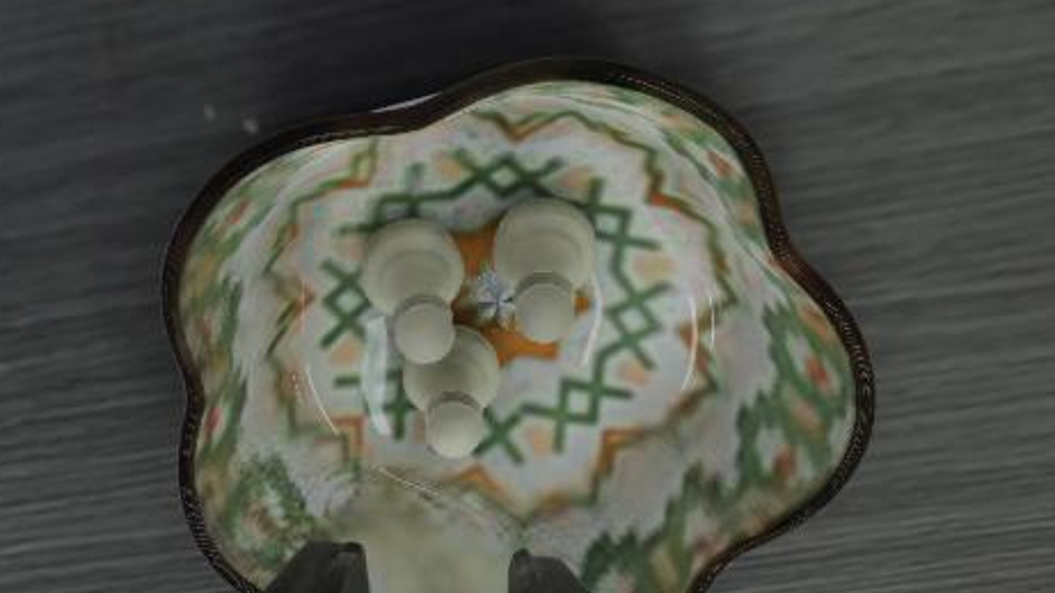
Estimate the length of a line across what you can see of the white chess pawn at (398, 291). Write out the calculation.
Actual size ~ 1.5 cm
Endpoints: (363, 291), (457, 291)
Apparent size = 457 - 363 = 94 px
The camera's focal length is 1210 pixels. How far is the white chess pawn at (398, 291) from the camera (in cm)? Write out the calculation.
Depth = focal length * actual size / apparent size = 1210 * 1.5 / 94 = 19.3 cm
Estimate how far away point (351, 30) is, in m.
0.181
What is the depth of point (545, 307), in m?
0.168
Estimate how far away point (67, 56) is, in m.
0.184
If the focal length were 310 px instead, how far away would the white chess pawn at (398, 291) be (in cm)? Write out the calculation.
Depth = focal length * actual size / apparent size = 310 * 1.5 / 94 = 4.9 cm
